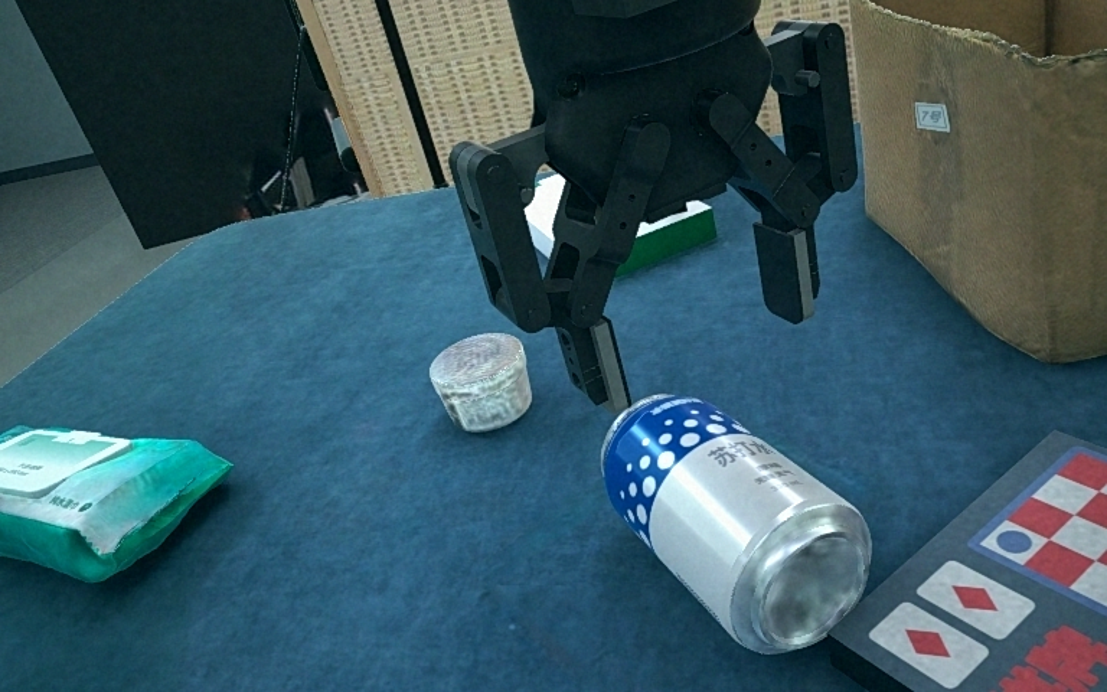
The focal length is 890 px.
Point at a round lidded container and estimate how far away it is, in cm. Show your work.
Location: (513, 404)
Opposite edges: (451, 419), (530, 392)
Span in pixels = sqrt((530 - 451)^2 + (419 - 392)^2) = 83 px
True span: about 4.9 cm
Depth = focal length * true span / span in pixels = 890 * 4.9 / 83 = 52.5 cm
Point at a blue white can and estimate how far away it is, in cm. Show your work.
Location: (694, 495)
Opposite edges: (674, 574), (788, 460)
Span in pixels = sqrt((788 - 674)^2 + (574 - 460)^2) = 161 px
True span: about 6.2 cm
Depth = focal length * true span / span in pixels = 890 * 6.2 / 161 = 34.3 cm
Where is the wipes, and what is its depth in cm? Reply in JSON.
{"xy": [95, 496], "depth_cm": 47.4}
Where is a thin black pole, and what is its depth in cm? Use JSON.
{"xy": [387, 19], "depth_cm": 122.0}
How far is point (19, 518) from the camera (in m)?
0.48
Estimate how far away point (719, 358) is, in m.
0.53
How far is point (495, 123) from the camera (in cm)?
155.0
